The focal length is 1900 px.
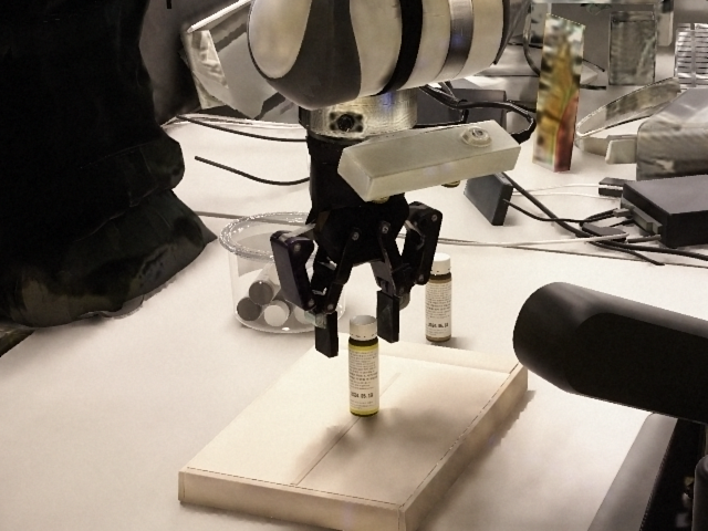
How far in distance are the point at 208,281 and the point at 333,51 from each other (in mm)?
658

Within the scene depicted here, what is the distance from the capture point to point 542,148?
215.5cm

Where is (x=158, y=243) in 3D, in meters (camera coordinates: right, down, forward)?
(-0.187, -0.021, 1.817)

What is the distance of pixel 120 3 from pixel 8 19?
17.1 centimetres

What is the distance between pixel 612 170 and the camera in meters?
2.14

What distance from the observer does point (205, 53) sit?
2.36 m

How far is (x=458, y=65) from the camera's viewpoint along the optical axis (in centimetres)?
127.0

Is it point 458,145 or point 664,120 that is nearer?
point 458,145

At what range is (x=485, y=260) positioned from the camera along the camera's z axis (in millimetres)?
1871

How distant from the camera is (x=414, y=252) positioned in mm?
1470

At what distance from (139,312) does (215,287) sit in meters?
0.09

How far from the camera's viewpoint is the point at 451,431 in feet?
4.71

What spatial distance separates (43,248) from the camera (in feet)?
5.63

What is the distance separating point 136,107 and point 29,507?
22.75 inches

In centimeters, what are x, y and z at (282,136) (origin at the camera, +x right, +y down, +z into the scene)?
(-8.6, -15.6, 229.4)

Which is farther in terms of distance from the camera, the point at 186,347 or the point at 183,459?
the point at 186,347

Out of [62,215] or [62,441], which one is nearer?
[62,441]
